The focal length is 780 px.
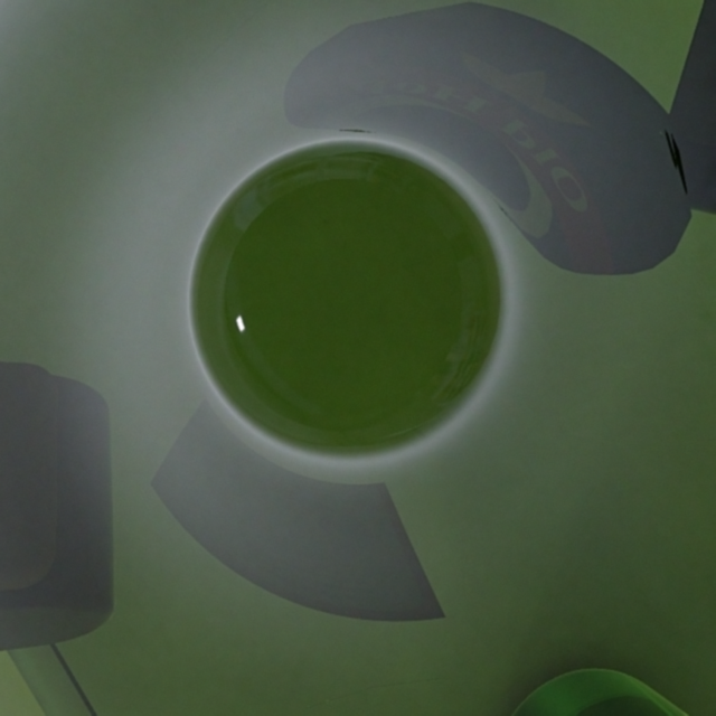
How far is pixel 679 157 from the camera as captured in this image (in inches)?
3.32

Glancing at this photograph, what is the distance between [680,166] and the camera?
85mm

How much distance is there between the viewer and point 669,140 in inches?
3.31
